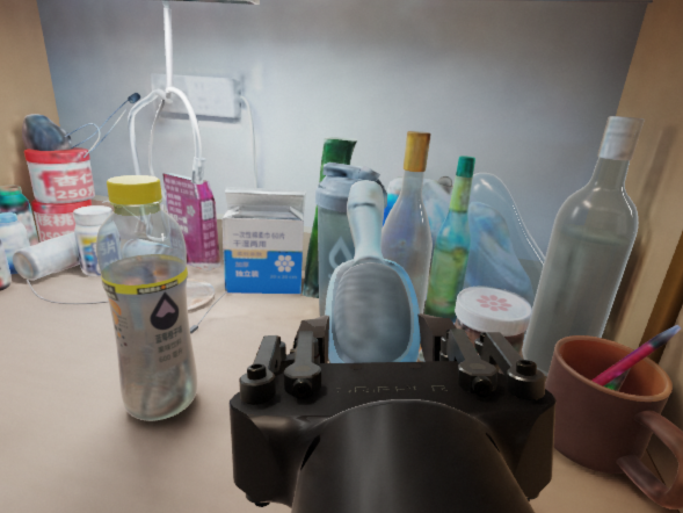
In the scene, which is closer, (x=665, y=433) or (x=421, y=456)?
(x=421, y=456)

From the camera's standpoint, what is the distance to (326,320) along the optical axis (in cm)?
19.5

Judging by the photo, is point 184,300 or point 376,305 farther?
point 184,300

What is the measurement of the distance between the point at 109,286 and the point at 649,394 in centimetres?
50.2

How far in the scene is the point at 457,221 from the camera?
0.54 metres

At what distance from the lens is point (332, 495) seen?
0.07 m

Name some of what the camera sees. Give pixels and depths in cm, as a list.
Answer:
- clear bottle (162, 333): 36.8 cm
- brown mug (585, 405): 35.3 cm
- light blue hairbrush (372, 333): 20.0 cm

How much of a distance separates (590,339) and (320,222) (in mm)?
344

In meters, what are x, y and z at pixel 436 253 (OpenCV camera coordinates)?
(0.133, -0.004, 0.559)

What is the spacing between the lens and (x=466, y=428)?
82mm

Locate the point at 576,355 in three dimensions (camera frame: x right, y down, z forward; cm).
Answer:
(25.1, 10.5, 42.2)

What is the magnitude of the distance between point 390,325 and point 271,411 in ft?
0.34

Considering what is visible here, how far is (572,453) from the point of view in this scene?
14.61 inches

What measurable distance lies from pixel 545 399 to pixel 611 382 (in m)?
0.36

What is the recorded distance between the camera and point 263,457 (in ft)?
0.34

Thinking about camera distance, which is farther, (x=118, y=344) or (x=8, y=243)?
(x=8, y=243)

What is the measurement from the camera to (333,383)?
12.4 centimetres

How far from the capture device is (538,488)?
0.353 feet
